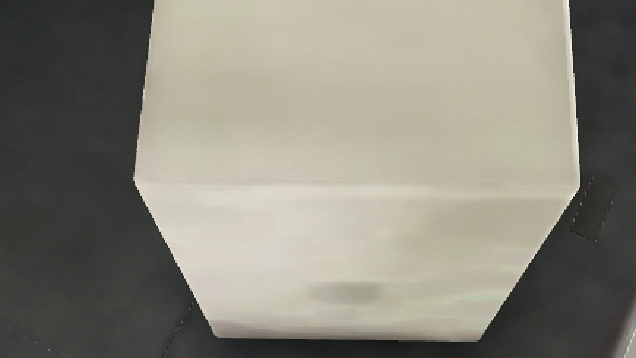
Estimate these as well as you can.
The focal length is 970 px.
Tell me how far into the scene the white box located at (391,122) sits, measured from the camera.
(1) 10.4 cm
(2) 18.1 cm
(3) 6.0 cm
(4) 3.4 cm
1
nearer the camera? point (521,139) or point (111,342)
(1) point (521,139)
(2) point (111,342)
1
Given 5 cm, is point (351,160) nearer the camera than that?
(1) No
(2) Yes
1
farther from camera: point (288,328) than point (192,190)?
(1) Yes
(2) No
1
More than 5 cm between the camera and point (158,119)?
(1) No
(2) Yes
2
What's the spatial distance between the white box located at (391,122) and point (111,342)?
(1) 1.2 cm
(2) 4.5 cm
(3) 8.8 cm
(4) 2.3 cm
3
